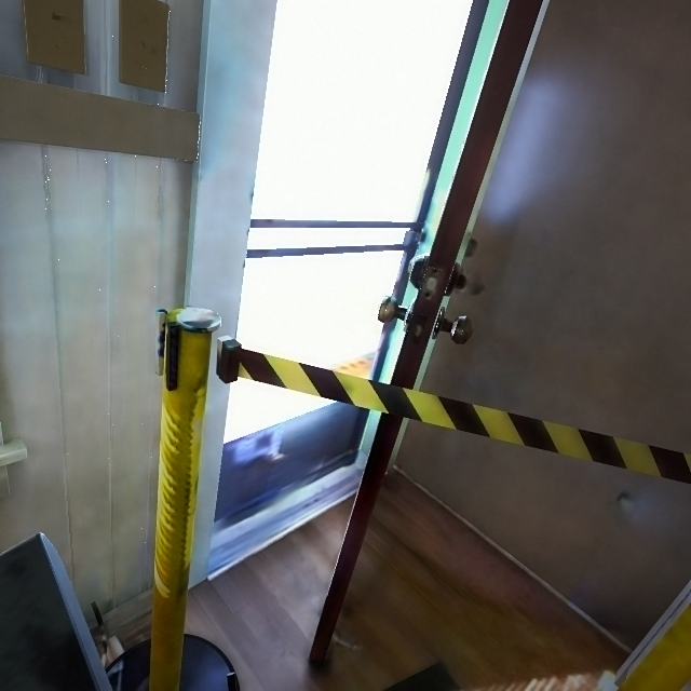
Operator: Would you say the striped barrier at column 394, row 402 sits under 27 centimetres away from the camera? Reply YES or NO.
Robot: NO.
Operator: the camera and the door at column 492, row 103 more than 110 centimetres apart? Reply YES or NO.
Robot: NO.
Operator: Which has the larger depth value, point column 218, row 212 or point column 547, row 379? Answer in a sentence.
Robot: It's point column 547, row 379.
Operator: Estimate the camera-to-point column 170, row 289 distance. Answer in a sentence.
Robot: The depth is 87.9 centimetres.
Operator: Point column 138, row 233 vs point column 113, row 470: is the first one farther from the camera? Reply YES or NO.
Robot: NO.
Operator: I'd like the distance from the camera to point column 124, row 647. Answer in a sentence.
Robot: The depth is 116.8 centimetres.
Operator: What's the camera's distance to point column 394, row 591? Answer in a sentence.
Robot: It's roughly 147.6 centimetres from the lens.
